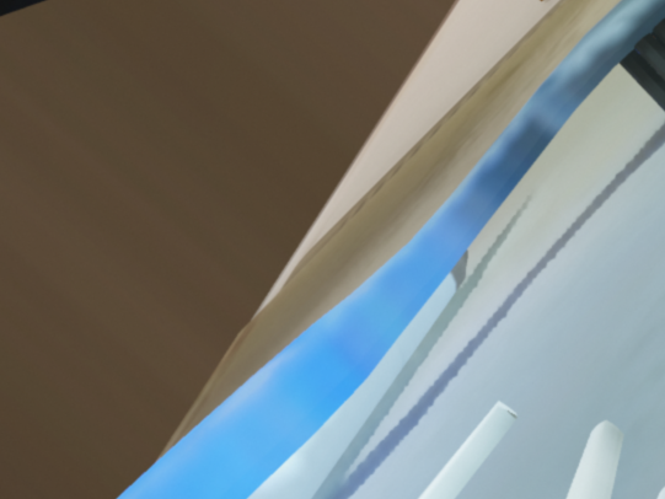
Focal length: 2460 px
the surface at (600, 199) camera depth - 12.0 inches
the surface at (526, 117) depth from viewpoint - 11.6 inches
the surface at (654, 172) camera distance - 11.4 inches
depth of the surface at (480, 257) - 13.7 inches
